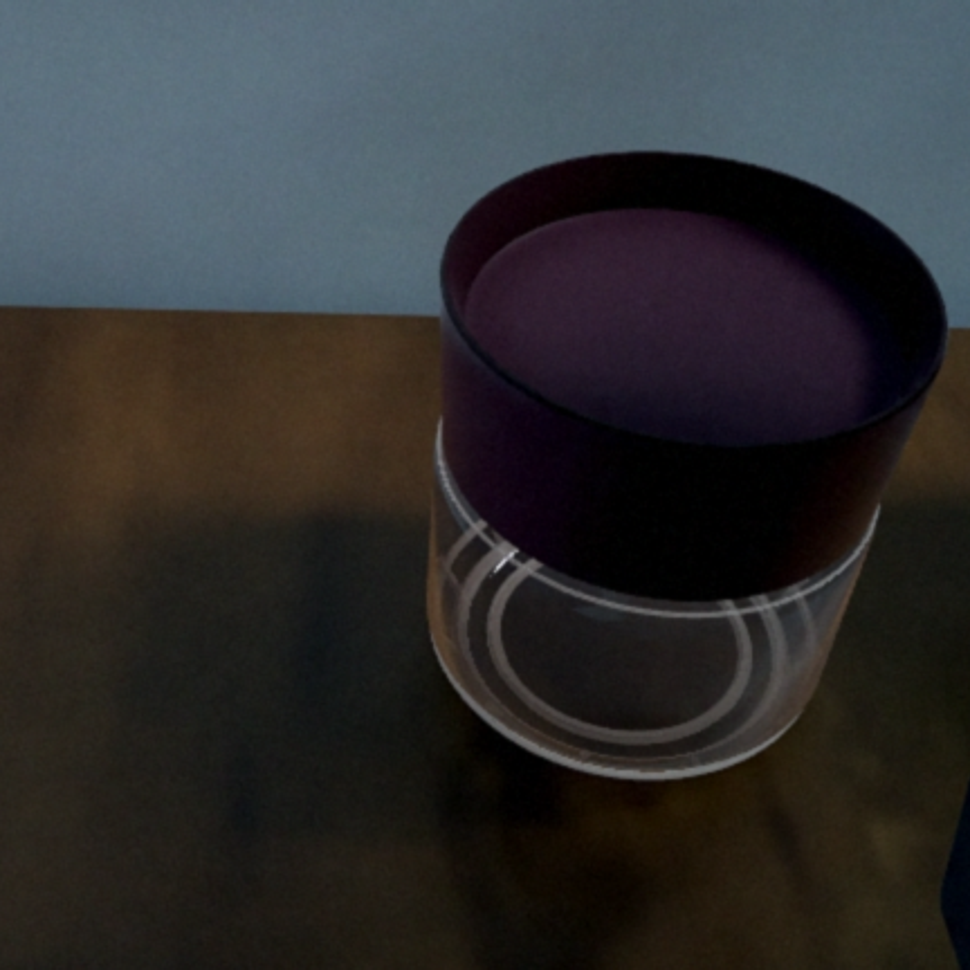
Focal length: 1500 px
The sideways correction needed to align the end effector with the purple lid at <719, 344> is 88 mm right.
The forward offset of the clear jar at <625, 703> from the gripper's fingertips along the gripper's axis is 146 mm.
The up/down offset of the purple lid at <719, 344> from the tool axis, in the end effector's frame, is 41 mm down.
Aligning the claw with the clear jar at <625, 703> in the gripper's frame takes 69 mm right and 105 mm down.
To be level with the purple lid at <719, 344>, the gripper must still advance 172 mm.
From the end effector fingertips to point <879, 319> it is 218 mm.
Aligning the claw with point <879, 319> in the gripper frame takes 122 mm right and 39 mm down.
